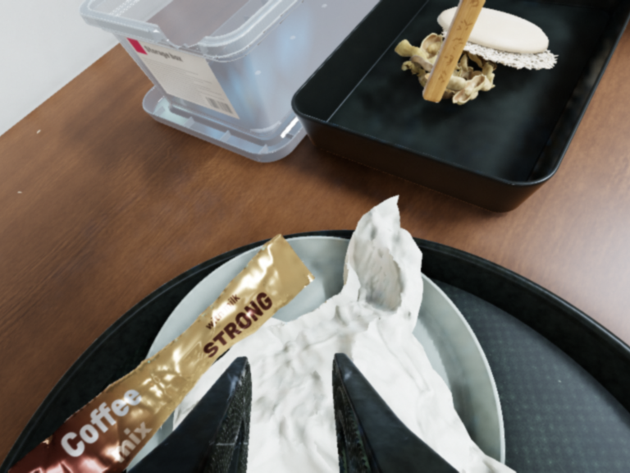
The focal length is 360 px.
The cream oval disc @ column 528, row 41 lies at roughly two hundred seventy-eight millimetres from the camera.
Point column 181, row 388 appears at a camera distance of one hundred seventy-four millimetres.
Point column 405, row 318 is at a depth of one hundred eighty millimetres.
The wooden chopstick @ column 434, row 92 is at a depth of one hundred forty millimetres.
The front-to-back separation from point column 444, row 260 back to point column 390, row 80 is one hundred fourteen millimetres.
